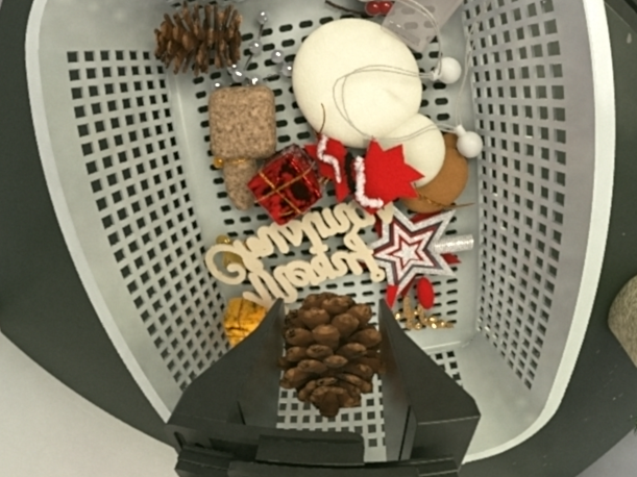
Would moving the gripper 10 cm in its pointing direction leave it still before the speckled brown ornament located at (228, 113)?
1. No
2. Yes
1.
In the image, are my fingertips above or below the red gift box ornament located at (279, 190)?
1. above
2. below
2.
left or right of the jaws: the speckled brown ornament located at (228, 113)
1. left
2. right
1.
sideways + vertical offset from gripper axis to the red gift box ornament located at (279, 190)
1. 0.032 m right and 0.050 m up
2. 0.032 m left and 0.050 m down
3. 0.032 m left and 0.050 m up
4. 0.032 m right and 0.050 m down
3.
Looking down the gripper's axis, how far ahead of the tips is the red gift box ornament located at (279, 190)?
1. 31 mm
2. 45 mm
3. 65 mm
2.
